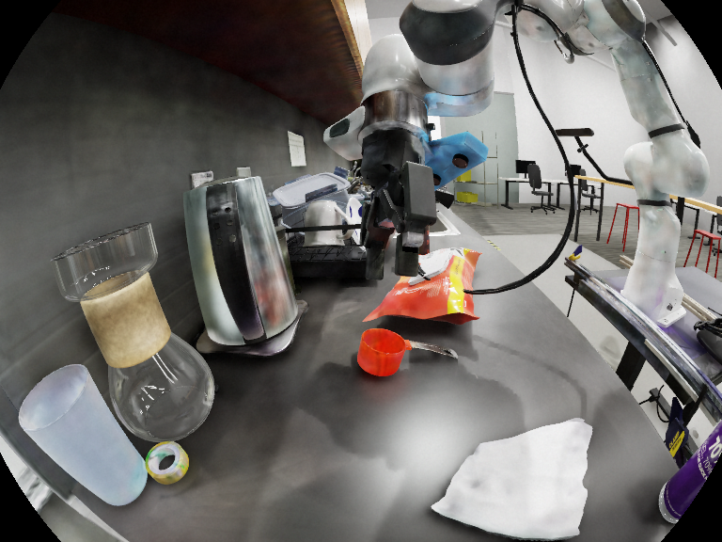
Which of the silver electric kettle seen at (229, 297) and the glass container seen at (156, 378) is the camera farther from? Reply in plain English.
The silver electric kettle, it's more distant.

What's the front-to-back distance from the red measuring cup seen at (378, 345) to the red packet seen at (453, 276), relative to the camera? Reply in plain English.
About 6.5 centimetres further away.

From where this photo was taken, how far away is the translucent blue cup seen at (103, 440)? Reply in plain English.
12.3 centimetres or so.

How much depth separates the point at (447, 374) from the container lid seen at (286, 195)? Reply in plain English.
Roughly 37.1 centimetres.

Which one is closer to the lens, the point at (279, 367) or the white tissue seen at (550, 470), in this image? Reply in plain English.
The white tissue seen at (550, 470) is nearer.

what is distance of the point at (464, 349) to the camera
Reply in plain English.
Looks like 33.3 centimetres.

